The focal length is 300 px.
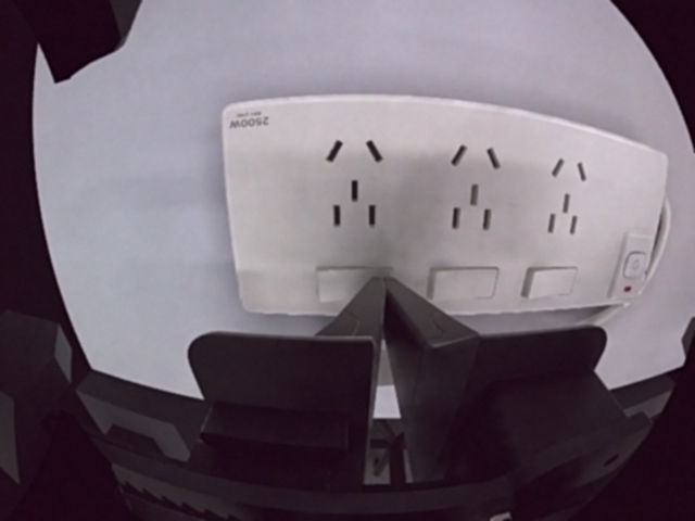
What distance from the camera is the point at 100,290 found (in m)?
0.155

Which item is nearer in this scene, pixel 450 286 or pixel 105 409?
pixel 450 286

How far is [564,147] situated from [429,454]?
0.379 ft

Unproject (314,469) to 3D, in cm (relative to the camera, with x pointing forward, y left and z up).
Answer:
(3.9, 0.5, -3.2)

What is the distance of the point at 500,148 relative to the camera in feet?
0.311

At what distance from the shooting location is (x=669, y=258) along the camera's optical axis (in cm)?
13.0

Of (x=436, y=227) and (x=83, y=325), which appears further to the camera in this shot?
(x=83, y=325)

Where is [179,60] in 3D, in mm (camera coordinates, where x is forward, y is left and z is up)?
(106, 79, 94)

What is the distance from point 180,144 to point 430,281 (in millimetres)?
128

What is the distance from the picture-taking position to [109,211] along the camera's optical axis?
134mm

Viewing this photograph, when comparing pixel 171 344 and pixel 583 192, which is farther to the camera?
pixel 171 344

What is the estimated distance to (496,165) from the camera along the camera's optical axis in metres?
0.099

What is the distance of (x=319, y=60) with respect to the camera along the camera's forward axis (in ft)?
0.352

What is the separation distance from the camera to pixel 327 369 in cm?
4.1

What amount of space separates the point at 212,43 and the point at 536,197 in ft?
0.504

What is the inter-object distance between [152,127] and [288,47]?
0.250 feet

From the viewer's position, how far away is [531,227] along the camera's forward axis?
105mm
